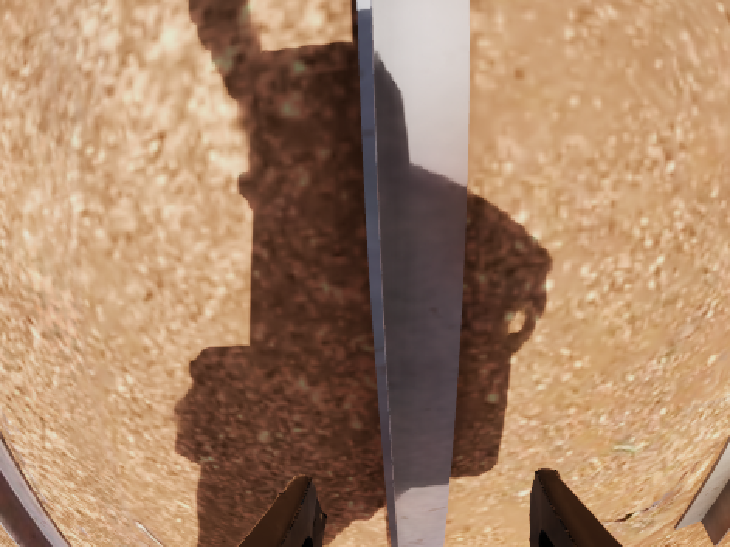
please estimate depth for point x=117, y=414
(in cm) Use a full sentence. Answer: From the lens, point x=117, y=414 is about 14.2 centimeters away.
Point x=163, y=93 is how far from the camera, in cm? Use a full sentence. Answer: In camera coordinates, point x=163, y=93 has a depth of 9.5 centimeters.
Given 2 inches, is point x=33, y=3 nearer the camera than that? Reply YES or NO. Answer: NO.
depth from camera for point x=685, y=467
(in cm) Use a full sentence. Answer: Point x=685, y=467 is at a depth of 15.4 centimeters.
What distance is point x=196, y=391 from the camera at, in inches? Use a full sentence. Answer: Relative to the camera, point x=196, y=391 sits at a depth of 5.3 inches.
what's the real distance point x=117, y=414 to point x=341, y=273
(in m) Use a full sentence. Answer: A straight line from point x=117, y=414 to point x=341, y=273 would be 0.108 meters long.
